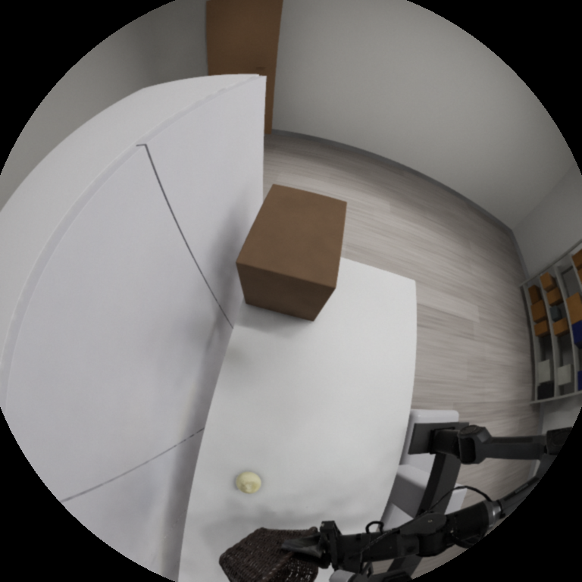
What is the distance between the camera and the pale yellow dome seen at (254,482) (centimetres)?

37.5 centimetres

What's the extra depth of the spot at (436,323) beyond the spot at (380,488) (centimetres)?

107.1 centimetres

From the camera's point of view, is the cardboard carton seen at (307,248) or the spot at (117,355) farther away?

The cardboard carton seen at (307,248)

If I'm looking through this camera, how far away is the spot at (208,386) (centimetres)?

65.2 centimetres

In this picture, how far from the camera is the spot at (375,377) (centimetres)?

54.7 centimetres

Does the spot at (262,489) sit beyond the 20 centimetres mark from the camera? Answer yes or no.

Yes

